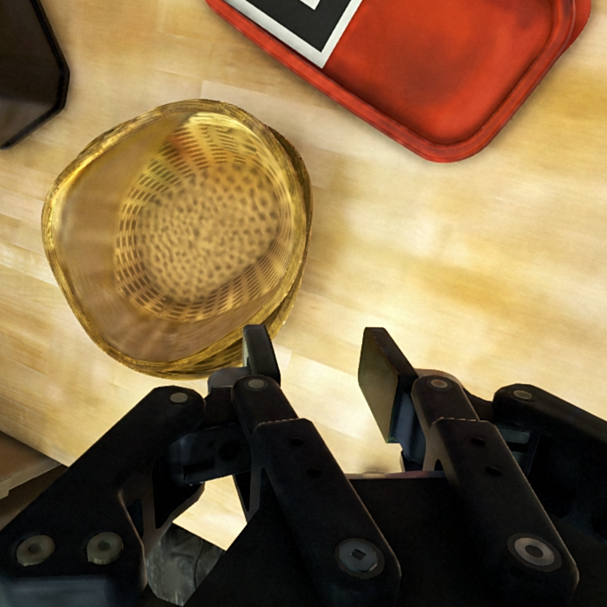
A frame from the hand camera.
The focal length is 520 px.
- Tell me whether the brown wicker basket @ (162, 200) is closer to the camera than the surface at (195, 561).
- Yes
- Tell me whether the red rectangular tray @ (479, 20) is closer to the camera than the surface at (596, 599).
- No
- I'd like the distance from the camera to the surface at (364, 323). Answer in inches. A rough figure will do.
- 16 in from the camera.
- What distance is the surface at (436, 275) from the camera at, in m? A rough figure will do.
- Roughly 0.38 m.
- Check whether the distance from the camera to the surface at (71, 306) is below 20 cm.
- No
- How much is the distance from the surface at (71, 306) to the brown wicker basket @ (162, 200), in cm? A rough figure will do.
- About 11 cm apart.
